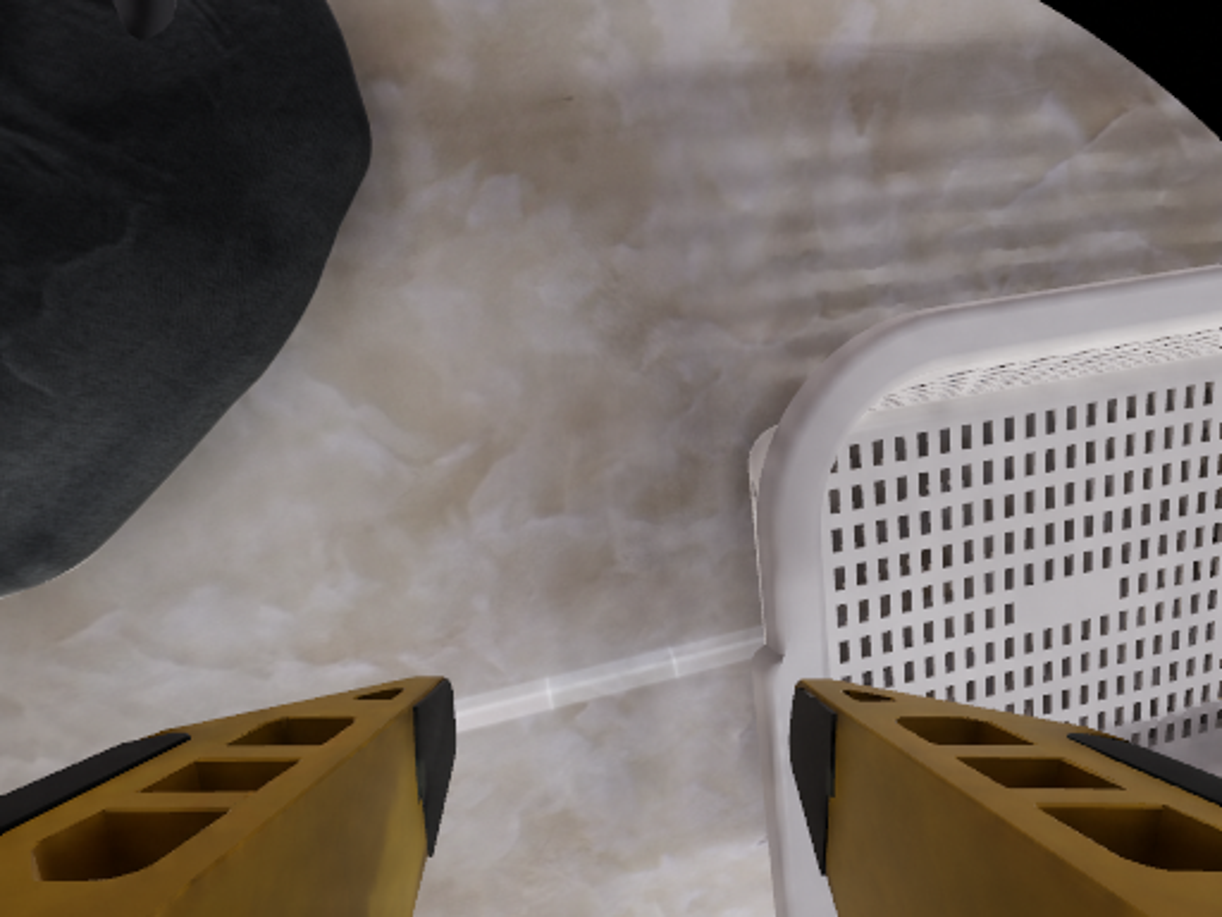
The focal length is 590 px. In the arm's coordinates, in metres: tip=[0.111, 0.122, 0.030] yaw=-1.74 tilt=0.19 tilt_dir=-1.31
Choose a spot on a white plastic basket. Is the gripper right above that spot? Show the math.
White plastic basket: at (1053, 337)
Where the gripper would land: (558, 512)
Error right in the picture ≈ 0.088 m
Error up in the picture ≈ 0.060 m
Picture right, in the arm's axes = (cos(yaw), sin(yaw)) = (cos(-1.74), sin(-1.74)) = (-0.168, -0.986)
Picture up, in the arm's axes = (-sin(yaw), cos(yaw)) = (0.986, -0.168)
Move = error right × picture right + error up × picture up = 0.088 × (-0.168, -0.986) + 0.060 × (0.986, -0.168) = (0.044, -0.097) m
Goal = tip + move = (0.111, 0.122) + (0.044, -0.097) = (0.155, 0.025) m
Distance to move = √(0.044² + (-0.097)²) = 0.107 m
Lined up (within 0.02 m)? 0.107 ≥ 0.02, so no
